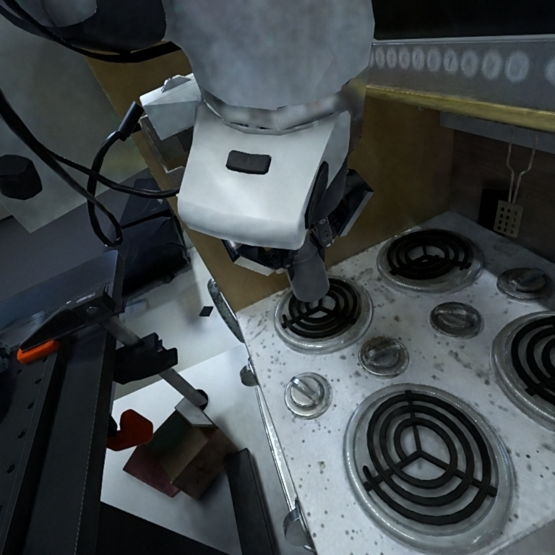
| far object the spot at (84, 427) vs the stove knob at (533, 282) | The stove knob at (533, 282). |
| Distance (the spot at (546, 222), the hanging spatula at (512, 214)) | 2.9 inches. |
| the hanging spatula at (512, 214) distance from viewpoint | 13.4 inches. |
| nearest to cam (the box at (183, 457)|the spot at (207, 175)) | The spot at (207, 175). |
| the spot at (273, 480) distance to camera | 32.4 inches. |
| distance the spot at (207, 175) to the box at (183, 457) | 32.9 inches. |
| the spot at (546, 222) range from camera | 14.7 inches. |
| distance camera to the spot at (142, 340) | 13.7 inches. |
